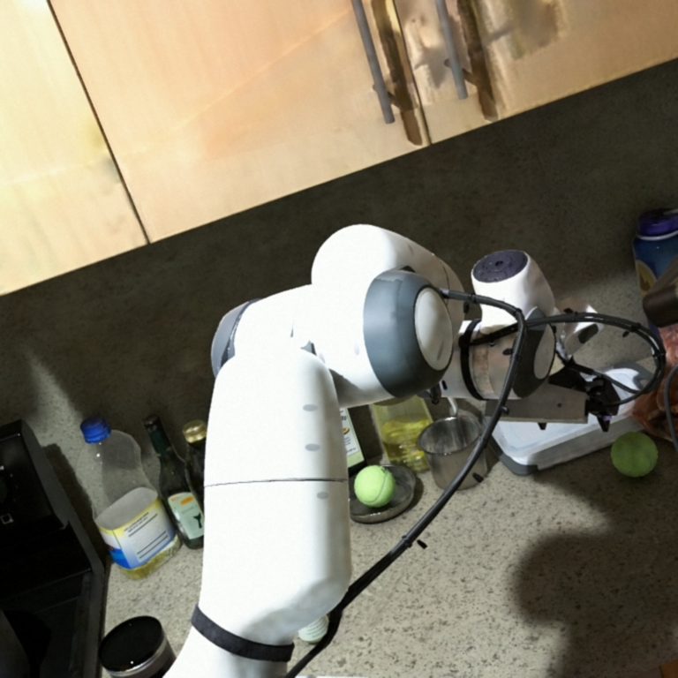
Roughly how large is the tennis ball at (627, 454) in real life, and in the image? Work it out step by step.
Actual size ≈ 6.6 cm
Opposite edges: (610, 454), (657, 454)
Apparent size = 657 - 610 = 47 px
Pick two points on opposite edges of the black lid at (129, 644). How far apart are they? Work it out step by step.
Actual size ≈ 7.7 cm
Opposite edges: (101, 663), (160, 624)
Apparent size = √((160 - 101)² + (663 - 624)²) = 71 px
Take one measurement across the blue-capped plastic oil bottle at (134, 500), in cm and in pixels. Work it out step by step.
Actual size ≈ 10.8 cm
Opposite edges: (93, 518), (157, 491)
Apparent size = √((157 - 93)² + (518 - 491)²) = 69 px
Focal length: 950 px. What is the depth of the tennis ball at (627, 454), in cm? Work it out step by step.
Distance = focal length · actual size / apparent size = 950 · 6.6 / 47 = 133.4 cm
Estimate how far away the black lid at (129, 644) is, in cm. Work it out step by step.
Distance = focal length · actual size / apparent size = 950 · 7.7 / 71 = 103.0 cm
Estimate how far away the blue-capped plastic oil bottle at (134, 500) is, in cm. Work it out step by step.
Distance = focal length · actual size / apparent size = 950 · 10.8 / 69 = 148.7 cm
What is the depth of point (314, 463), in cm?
68.7
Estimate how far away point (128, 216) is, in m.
1.130
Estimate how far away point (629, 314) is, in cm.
165.4
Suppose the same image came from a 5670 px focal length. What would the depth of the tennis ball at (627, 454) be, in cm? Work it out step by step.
Distance = focal length · actual size / apparent size = 5670 · 6.6 / 47 = 796.2 cm
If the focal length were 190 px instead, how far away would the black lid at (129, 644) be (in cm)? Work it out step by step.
Distance = focal length · actual size / apparent size = 190 · 7.7 / 71 = 20.6 cm
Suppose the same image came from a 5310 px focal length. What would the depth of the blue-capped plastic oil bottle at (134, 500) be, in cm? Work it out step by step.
Distance = focal length · actual size / apparent size = 5310 · 10.8 / 69 = 831.1 cm
